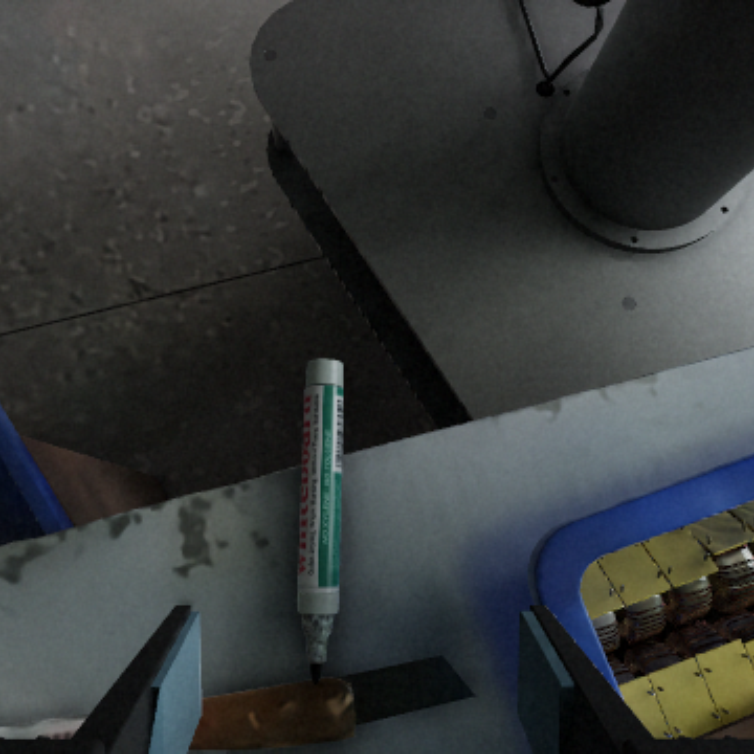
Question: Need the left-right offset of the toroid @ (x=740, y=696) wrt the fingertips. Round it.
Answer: right 13 cm

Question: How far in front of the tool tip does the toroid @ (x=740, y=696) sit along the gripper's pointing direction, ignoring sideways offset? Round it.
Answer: around 6 cm

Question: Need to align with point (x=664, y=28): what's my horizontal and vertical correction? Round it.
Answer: right 19 cm; up 27 cm

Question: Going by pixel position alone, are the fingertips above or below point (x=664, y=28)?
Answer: below

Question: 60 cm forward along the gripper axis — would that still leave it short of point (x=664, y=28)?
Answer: nope

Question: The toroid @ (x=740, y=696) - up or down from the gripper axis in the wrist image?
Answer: down

